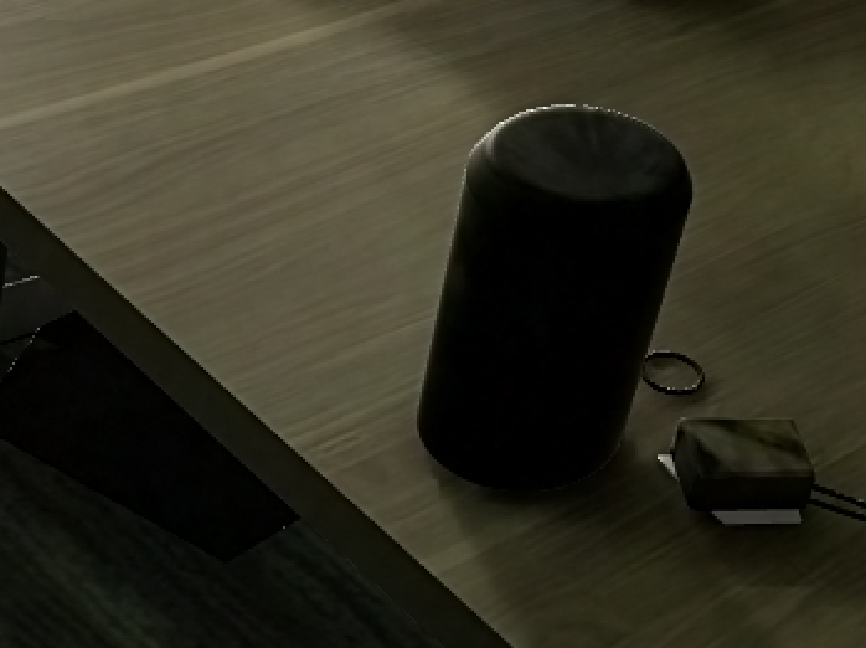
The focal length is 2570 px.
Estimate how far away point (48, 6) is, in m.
1.471
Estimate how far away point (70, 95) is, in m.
1.399
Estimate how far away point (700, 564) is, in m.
1.188
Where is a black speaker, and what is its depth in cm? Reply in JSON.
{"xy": [566, 182], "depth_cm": 114.1}
